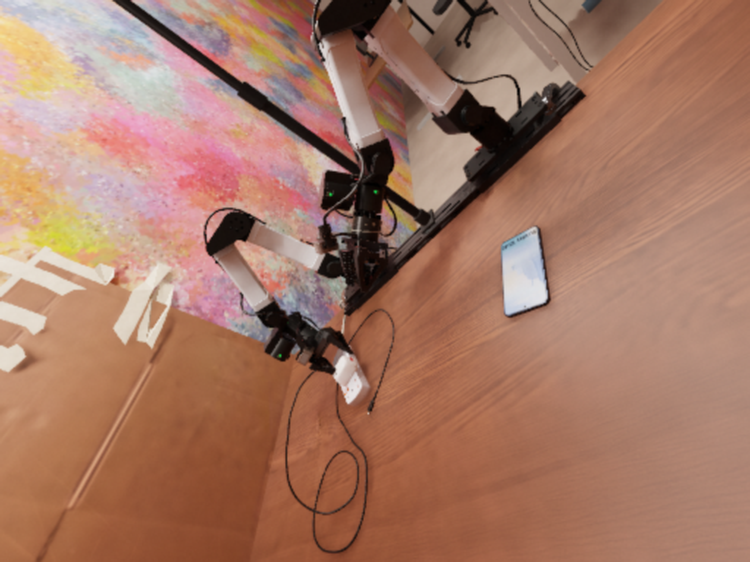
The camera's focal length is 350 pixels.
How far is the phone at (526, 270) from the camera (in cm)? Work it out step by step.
True size ~ 7.5 cm
Edge pixels: (502, 274), (546, 268)
Size in the image = sqrt((546 - 502)**2 + (274 - 268)**2) = 44 px
Distance = focal length * true size / size in the image = 350 * 7.5 / 44 = 59.7 cm
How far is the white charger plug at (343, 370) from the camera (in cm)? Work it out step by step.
True size ~ 6.6 cm
Edge pixels: (337, 381), (352, 357)
Size in the image = sqrt((352 - 337)**2 + (381 - 357)**2) = 28 px
Distance = focal length * true size / size in the image = 350 * 6.6 / 28 = 82.5 cm
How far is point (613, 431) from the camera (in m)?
0.376
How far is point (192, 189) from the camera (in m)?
1.574
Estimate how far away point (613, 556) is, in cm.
33.0
